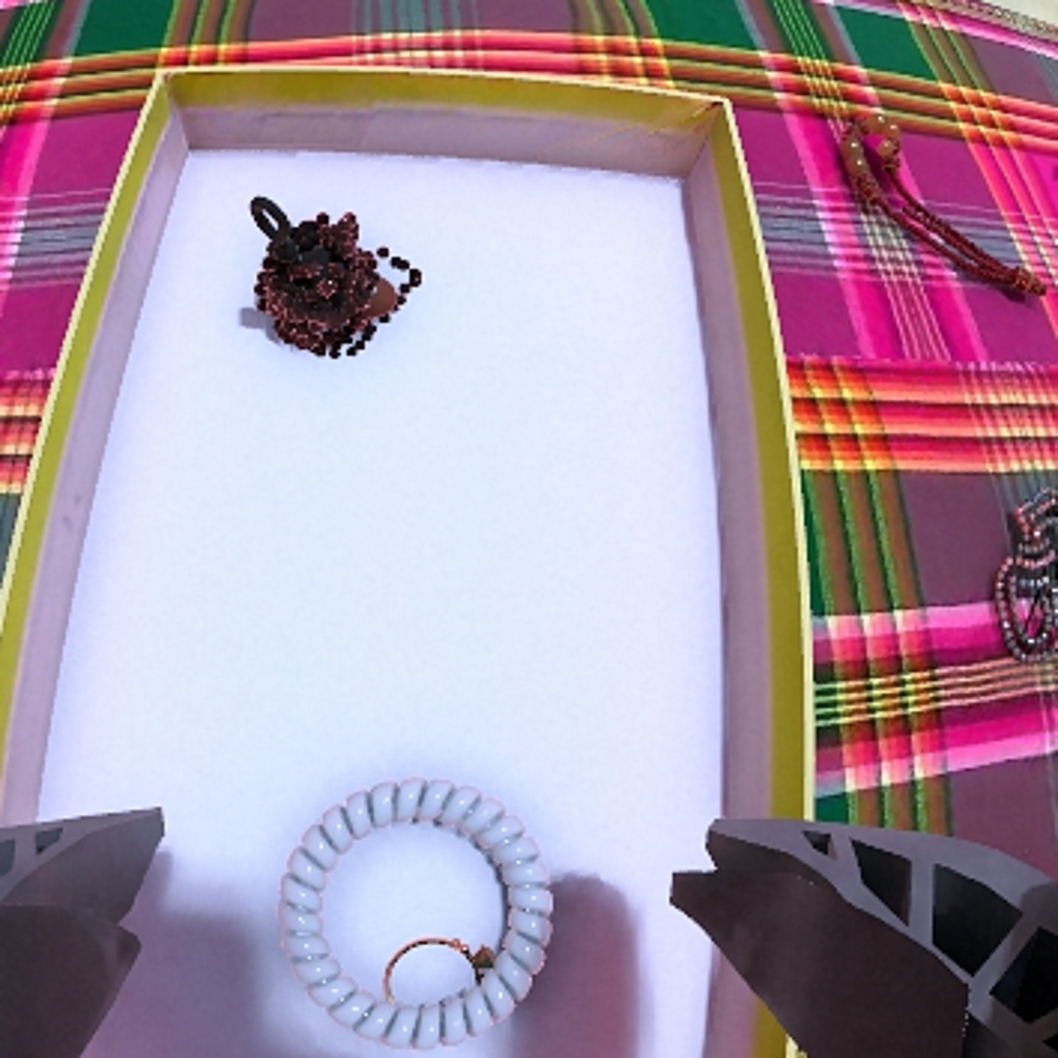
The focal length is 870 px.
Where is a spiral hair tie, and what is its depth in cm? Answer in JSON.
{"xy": [506, 829], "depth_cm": 15.8}
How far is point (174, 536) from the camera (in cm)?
19.3
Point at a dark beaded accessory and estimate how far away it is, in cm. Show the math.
Pixel: (300, 273)
Endpoints: (275, 317), (355, 219)
Size in pixels = √((355 - 275)² + (317 - 219)²) = 127 px
Physical size ≈ 3.0 cm
Distance from the camera = focal length × physical size / size in pixels = 870 × 3.0 / 127 = 20.6 cm
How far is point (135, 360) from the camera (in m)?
0.21
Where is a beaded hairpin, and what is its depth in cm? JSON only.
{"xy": [1050, 545], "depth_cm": 19.2}
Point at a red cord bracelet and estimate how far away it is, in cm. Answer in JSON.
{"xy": [859, 130], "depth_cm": 24.2}
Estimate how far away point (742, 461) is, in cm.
18.8
